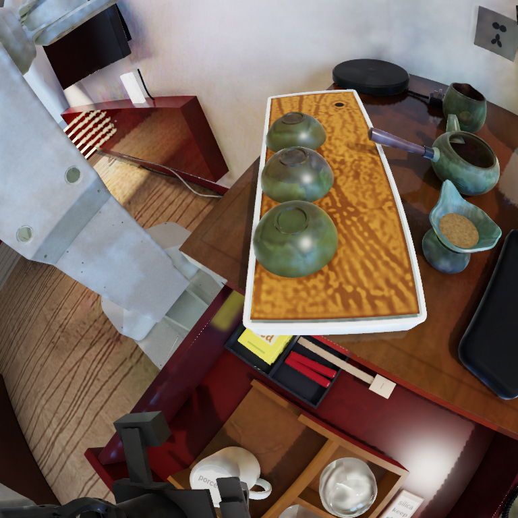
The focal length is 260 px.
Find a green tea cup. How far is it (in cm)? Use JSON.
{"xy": [293, 167], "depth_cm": 24.8}
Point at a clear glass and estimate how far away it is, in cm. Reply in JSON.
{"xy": [347, 496], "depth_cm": 20.1}
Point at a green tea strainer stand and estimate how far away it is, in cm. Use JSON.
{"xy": [448, 242], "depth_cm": 17.1}
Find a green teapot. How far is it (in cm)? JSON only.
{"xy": [479, 177], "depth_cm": 20.2}
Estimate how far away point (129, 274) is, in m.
0.564
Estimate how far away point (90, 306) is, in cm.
140.2
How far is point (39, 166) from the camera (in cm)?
26.1
